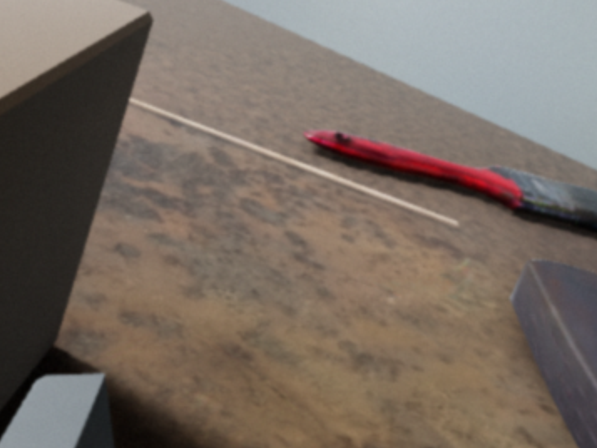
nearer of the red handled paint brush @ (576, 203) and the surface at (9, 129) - the surface at (9, 129)
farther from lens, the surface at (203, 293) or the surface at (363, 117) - the surface at (363, 117)
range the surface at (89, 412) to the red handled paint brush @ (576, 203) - 0.561 m
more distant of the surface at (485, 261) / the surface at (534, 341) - the surface at (485, 261)
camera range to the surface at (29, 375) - 0.334 m
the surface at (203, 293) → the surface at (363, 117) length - 0.310 m
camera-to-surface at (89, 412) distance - 0.110 m
